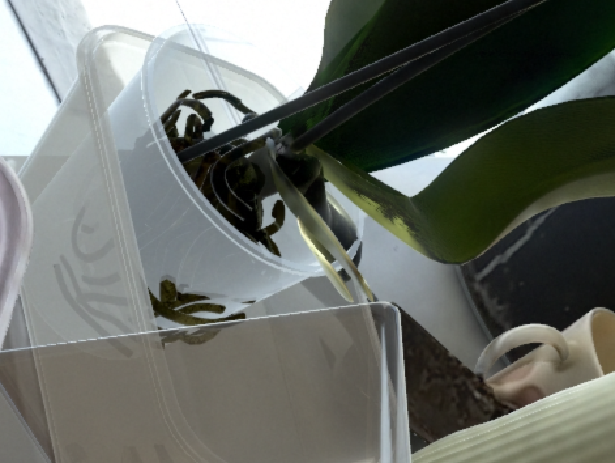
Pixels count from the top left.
Depth-wise, how much farther is point (415, 71) than point (589, 100)? Answer in a sentence. Point (415, 71) is more remote from the camera than point (589, 100) by 64 millimetres.
Could you estimate how far the potted orchid at (474, 35) is from the camera? Answer in a sentence. The depth of the potted orchid at (474, 35) is 346 millimetres.
Distance of point (235, 175) from camera < 930 millimetres? Yes or no? Yes.
Could you estimate how far point (517, 161) is from the camera? Answer in a sentence. The scene depth at point (517, 161) is 329 millimetres.
Which is farther from the spot the photo was taken from, point (28, 20) or point (610, 420)? Answer in a sentence. In terms of distance to the camera, between point (28, 20) and point (610, 420) the larger belongs to point (28, 20).
